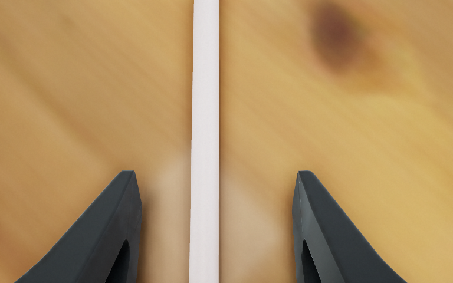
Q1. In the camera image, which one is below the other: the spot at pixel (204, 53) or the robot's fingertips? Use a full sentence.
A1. The robot's fingertips appear below the spot at pixel (204, 53) in the camera image.

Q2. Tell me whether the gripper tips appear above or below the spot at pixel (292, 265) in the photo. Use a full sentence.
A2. The gripper tips appear above the spot at pixel (292, 265) in the photo.

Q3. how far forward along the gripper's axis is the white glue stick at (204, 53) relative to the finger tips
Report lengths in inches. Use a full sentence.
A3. Looking down the gripper's axis, the fingertips are behind the white glue stick at (204, 53) by 1.4 inches.

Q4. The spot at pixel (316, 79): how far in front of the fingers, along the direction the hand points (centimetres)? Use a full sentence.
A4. The approach depth from the fingertips to the spot at pixel (316, 79) is about 3.5 centimetres.

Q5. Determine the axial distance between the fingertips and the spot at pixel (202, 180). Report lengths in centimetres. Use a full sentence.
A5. The spot at pixel (202, 180) lies ahead of the gripper tips, along the gripper axis, by 0.6 centimetres.

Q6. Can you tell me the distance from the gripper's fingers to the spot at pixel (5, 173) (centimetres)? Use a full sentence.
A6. Right now, the spot at pixel (5, 173) is 5.9 centimetres from the gripper tips.

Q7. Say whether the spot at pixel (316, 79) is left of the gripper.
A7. No.

